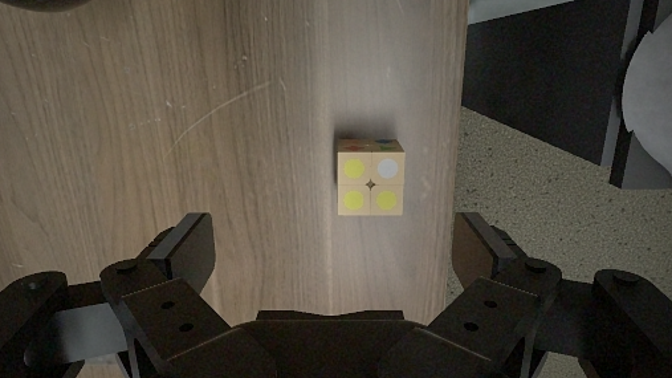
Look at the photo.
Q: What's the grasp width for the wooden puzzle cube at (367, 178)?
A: My estimate is 4.9 centimetres.
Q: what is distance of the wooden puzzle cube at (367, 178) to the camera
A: I'd estimate 30.9 centimetres.
